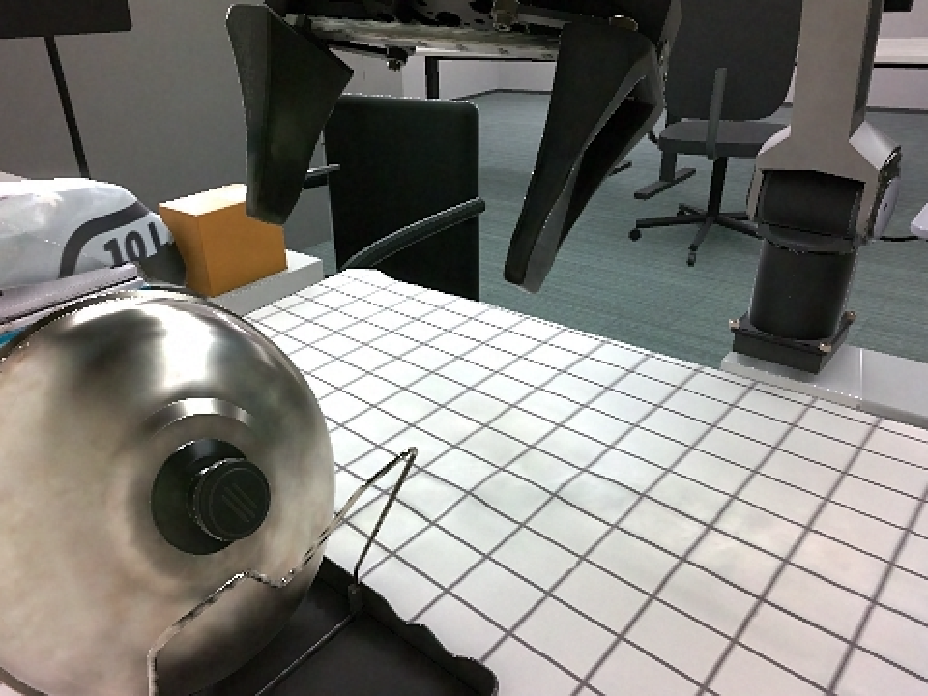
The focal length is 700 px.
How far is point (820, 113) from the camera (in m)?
0.52
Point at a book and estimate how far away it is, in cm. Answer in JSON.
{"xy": [10, 327], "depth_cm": 69.4}
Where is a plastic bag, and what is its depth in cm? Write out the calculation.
Position in the image: (8, 225)
Opposite edges: (23, 181), (28, 285)
Size in pixels = √((28 - 23)² + (285 - 181)²) = 104 px
Real size ≈ 10.9 cm
Distance from the camera = focal length · real size / size in pixels = 700 · 10.9 / 104 = 73.4 cm
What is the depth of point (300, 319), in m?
0.80
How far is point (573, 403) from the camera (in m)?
0.61
